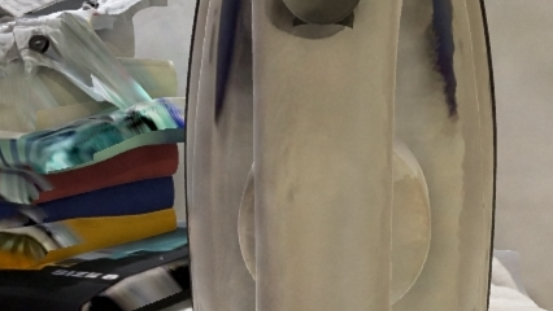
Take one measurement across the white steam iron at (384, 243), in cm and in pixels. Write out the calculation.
True size ≈ 8.7 cm
Endpoints: (186, 243), (492, 243)
Size in pixels = 492 − 186 = 306 px
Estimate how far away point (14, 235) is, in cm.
56.8
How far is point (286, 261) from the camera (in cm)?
14.8
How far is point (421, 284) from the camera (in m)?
0.22
